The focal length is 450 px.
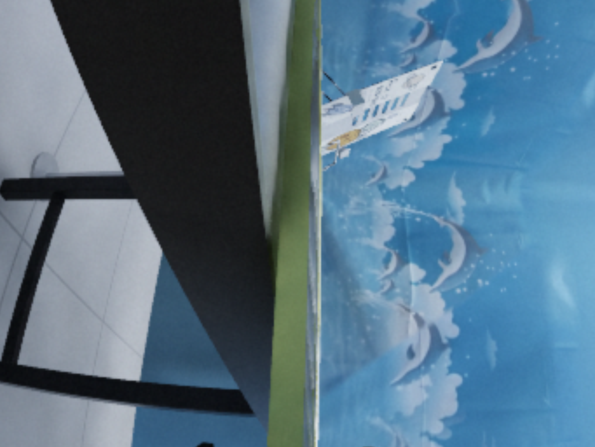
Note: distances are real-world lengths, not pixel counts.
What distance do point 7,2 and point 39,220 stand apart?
60.0 centimetres

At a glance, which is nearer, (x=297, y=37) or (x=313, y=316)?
(x=313, y=316)

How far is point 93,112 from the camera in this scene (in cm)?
142.1

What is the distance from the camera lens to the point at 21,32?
94.6cm

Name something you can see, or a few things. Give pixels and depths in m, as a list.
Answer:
- yellow book [295,262]: 0.089 m
- white reading stand [414,84]: 0.560 m

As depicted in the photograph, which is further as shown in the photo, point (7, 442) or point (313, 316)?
point (7, 442)

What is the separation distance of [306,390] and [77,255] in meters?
1.466

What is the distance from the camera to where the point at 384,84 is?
1.704ft

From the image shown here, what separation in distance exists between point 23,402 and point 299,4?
4.095ft

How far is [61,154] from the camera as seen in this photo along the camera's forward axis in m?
1.229

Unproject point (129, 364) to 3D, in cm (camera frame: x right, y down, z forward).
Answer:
(-72.4, 60.1, 177.8)

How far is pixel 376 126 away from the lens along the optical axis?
678mm

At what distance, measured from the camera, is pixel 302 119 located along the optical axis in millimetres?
109

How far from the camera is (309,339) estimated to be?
3.19 inches

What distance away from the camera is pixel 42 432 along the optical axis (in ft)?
3.461

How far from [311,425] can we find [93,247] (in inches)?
61.80

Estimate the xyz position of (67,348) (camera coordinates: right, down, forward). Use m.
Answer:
(-0.730, 0.389, 1.254)

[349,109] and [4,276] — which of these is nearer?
[349,109]
